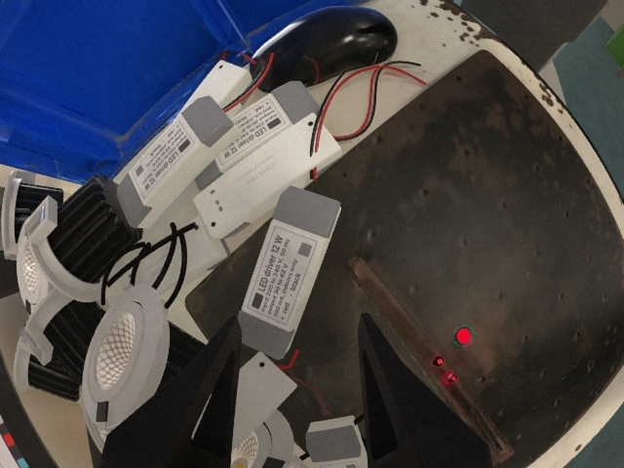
**Question:** From this vantage point, how far off is the white driver box @ (x=278, y=287)?
**Answer:** 136 mm, roughly.

**Question:** Depth of the upturned driver box @ (x=285, y=149) from the viewer?
**Answer:** 149 mm, roughly.

**Question:** If you stretched a string from the upturned driver box @ (x=285, y=149) straight to the spot at pixel (x=540, y=134), how long would it be?
**Answer:** Straight line: 179 mm.

**Question:** Can you tell how far the spot at pixel (x=556, y=189) is from the camera?
**Answer:** I'd say 130 mm.

**Question:** How far does the spot at pixel (x=568, y=162) lie from the point of view of this shot?
**Answer:** Maybe 128 mm.

**Question:** i need the depth for the spot at pixel (x=144, y=92)
**Answer:** It's roughly 164 mm from the lens.

**Question:** Which one is closer to the lens, the spot at pixel (x=540, y=134) or the spot at pixel (x=104, y=177), in this image?
**Answer:** That would be the spot at pixel (x=540, y=134).

